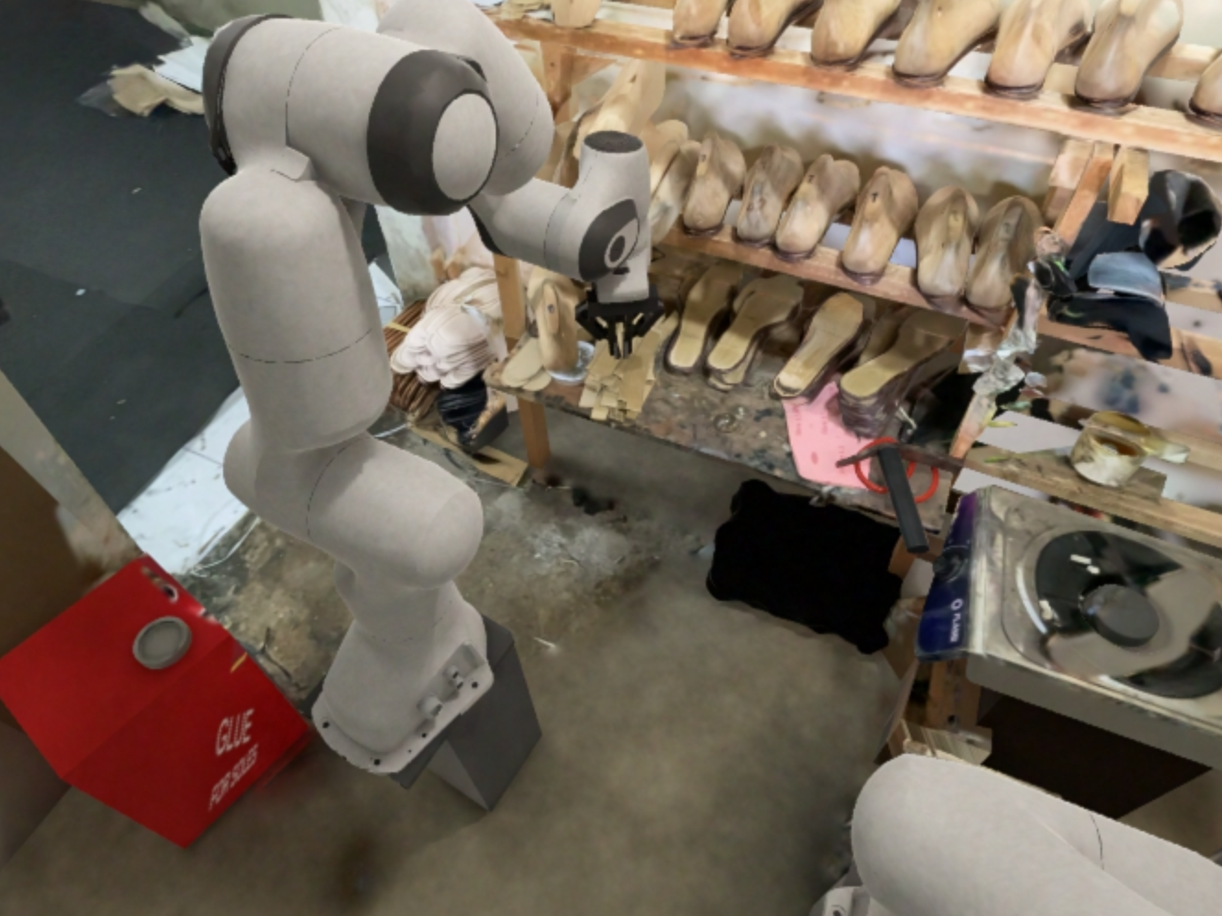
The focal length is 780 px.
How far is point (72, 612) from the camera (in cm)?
108.1
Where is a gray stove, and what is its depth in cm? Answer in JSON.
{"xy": [1138, 605], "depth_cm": 96.0}
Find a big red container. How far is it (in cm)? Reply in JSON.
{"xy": [199, 730], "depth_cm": 109.2}
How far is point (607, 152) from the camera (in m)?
0.87
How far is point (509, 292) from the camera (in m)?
1.28
